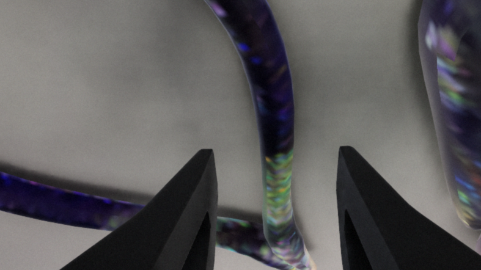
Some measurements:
> Is my end effector aligned on the spot at pixel 63,211 inside 32 millimetres?
A. Yes B. No
B
> Would the gripper still be short of the spot at pixel 63,211 after advancing 40 millimetres in the direction it points?
A. No B. Yes
A
